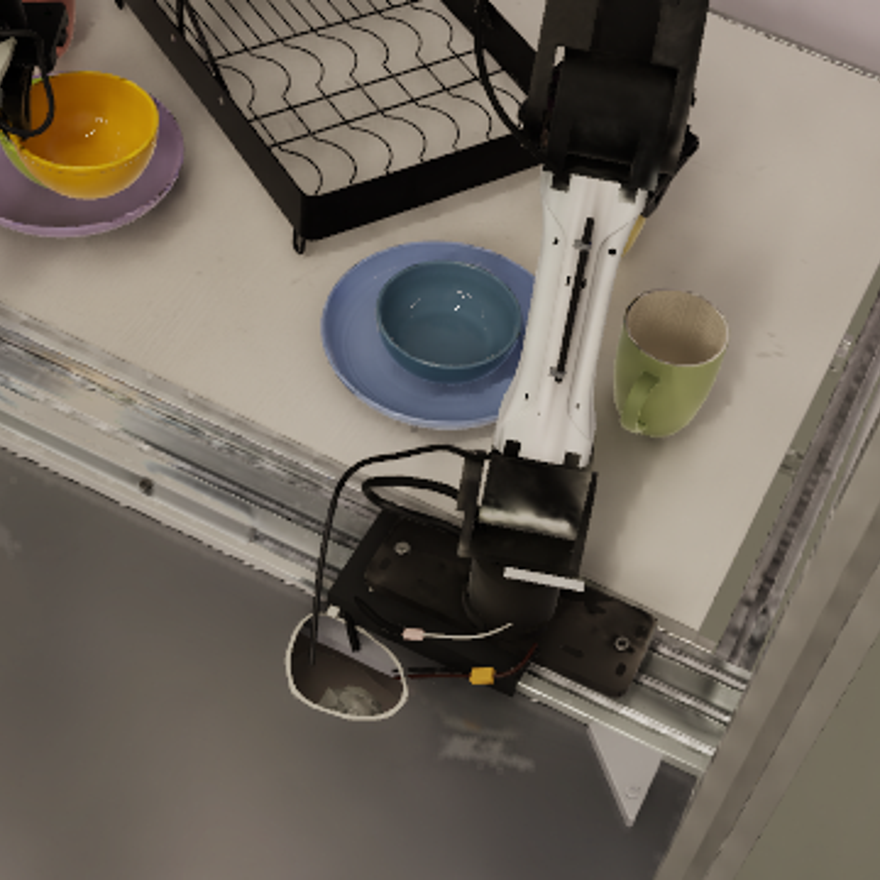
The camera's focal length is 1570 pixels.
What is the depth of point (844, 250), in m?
1.428
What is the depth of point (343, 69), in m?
1.492
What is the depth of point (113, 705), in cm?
105.5
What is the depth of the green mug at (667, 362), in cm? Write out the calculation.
Actual size ≈ 11.7 cm
Edge pixels: (650, 434), (685, 291)
Size in pixels = √((685 - 650)² + (434 - 291)²) = 147 px
Depth = focal length × actual size / size in pixels = 1570 × 11.7 / 147 = 125.0 cm
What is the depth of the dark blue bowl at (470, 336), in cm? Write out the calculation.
Actual size ≈ 11.7 cm
Edge pixels: (377, 321), (523, 321)
Size in pixels = 523 - 377 = 146 px
Depth = focal length × actual size / size in pixels = 1570 × 11.7 / 146 = 125.8 cm
